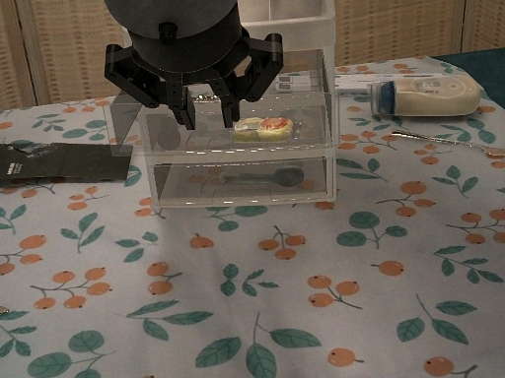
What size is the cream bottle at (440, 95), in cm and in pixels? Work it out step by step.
Physical span: about 15.2 cm
Endpoints: (370, 95), (480, 95)
Span in pixels = 480 - 370 = 110 px
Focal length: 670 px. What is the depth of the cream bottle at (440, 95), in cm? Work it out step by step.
Depth = focal length * physical span / span in pixels = 670 * 15.2 / 110 = 92.6 cm
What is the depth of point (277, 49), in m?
0.477
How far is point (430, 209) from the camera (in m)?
0.746
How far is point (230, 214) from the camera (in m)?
0.768
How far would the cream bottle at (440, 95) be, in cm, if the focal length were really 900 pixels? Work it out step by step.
Depth = focal length * physical span / span in pixels = 900 * 15.2 / 110 = 124.4 cm
